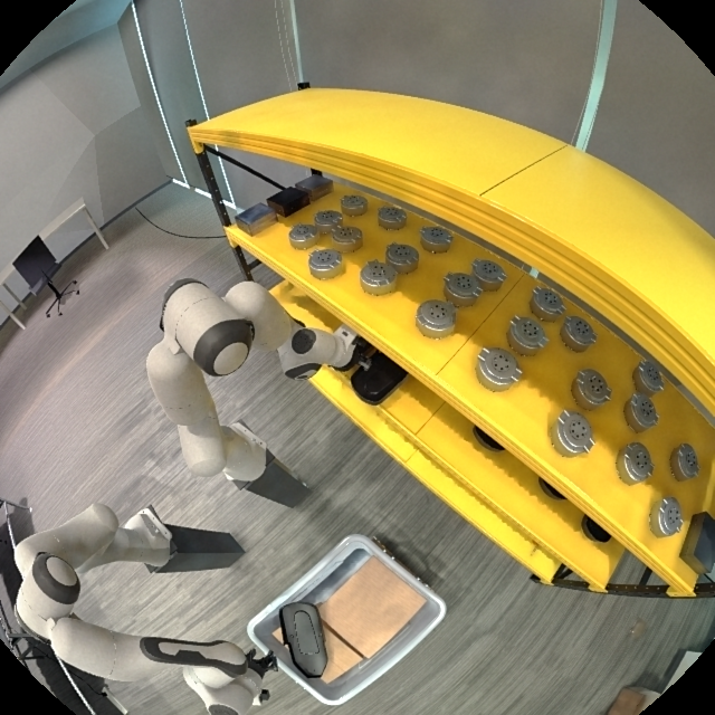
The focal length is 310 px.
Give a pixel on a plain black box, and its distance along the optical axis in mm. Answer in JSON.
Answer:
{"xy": [291, 199], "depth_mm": 1020}

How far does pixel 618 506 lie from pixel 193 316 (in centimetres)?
91.1

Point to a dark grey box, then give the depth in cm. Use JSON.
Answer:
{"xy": [318, 186], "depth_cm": 105.8}

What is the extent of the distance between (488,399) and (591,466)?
288mm

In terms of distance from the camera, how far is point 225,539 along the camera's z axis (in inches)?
49.98

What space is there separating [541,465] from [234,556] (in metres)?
1.432

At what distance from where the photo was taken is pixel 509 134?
18.38 inches

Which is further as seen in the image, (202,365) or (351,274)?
(351,274)

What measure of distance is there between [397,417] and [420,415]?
0.081 meters

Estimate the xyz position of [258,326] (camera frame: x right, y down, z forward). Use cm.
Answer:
(-18.6, -5.8, 56.9)

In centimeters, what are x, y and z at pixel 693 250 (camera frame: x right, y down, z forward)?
(54.5, -17.3, 27.4)

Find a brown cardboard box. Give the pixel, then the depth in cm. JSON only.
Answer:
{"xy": [362, 610], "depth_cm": 84.8}

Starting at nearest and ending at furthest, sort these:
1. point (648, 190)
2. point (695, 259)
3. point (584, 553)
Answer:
point (695, 259) → point (648, 190) → point (584, 553)

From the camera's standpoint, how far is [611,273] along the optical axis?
0.773ft

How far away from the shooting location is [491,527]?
115.0 centimetres

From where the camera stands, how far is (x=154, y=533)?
0.785 meters

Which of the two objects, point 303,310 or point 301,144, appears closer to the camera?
point 301,144

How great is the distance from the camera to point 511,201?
303 mm

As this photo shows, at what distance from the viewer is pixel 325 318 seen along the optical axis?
129.5cm

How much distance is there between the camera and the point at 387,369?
3.584 ft

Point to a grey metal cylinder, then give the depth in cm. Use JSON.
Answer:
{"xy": [635, 470], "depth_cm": 44.8}
